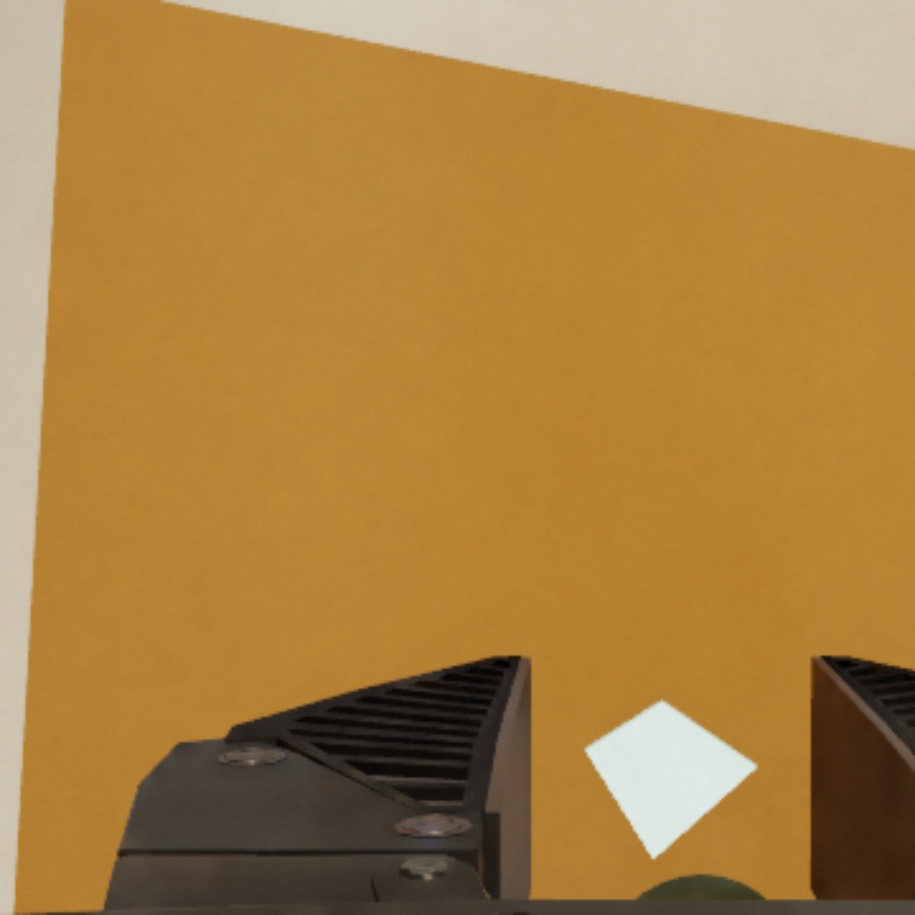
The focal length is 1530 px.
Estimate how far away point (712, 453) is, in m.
0.189
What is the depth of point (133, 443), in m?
0.189
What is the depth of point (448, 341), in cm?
18.8
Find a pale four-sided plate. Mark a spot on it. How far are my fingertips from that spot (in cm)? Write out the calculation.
Where the fingertips would meet: at (670, 772), depth ≈ 17.6 cm
Pale four-sided plate: at (667, 776), depth ≈ 18.8 cm
Forward = object depth − fingertip depth = 18.8 − 17.6 = 1.2 cm
Right of the fingertips ≈ 0.0 cm
Down from the fingertips ≈ 0.3 cm
Distance = √(forward² + right² + down²) = √(1.2² + 0.0² + 0.3²) = 1.2 cm
